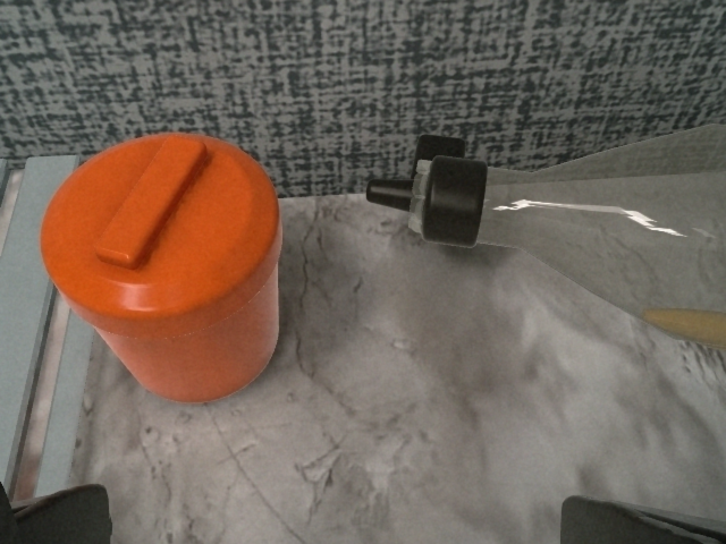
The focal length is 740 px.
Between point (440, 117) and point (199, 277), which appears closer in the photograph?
point (199, 277)

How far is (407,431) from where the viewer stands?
239mm

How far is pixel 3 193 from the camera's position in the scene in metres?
0.306

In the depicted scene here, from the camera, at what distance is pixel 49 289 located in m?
0.271

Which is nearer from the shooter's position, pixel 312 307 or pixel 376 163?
pixel 312 307

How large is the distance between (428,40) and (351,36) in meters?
0.030

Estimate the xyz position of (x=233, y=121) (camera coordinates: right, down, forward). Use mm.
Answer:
(-54, -63, 310)

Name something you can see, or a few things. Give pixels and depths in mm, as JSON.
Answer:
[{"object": "orange container", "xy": [199, 298], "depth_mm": 188}]

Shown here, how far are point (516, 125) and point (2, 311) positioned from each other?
22.0 cm

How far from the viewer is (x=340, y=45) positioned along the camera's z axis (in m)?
0.283

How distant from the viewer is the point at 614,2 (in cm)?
27.8

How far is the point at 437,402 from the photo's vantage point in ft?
0.801

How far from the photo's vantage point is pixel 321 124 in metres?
0.315

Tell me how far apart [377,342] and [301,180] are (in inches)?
4.47

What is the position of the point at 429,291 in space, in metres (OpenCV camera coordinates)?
(0.024, 0.007, 0.270)

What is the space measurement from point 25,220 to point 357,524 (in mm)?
175

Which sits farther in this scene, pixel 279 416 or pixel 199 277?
pixel 279 416

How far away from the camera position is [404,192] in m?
0.252
